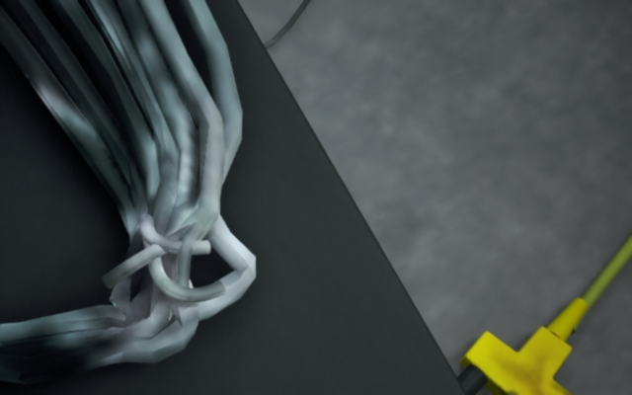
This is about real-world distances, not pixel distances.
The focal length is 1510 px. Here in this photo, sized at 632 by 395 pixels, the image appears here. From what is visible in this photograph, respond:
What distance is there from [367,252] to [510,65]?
1.160 meters

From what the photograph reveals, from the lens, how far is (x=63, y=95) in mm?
357

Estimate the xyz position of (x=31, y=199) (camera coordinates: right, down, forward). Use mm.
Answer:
(-68, 1, 361)

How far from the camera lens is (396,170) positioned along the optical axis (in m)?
1.444

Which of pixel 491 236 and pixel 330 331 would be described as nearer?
pixel 330 331

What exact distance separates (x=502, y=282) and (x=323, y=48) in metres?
0.289

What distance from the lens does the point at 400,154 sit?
1.451m

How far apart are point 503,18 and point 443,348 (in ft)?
1.174

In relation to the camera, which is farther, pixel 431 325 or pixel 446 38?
pixel 446 38

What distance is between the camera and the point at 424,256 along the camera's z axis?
4.641ft

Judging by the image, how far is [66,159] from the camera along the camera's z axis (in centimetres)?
36.7

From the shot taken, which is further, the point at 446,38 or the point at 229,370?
the point at 446,38

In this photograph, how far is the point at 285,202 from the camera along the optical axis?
371 mm

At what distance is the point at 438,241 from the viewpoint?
1423mm

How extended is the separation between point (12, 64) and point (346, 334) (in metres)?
0.106

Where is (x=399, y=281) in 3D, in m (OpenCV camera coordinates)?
(0.020, 0.021, 0.368)

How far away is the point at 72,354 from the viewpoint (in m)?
0.323
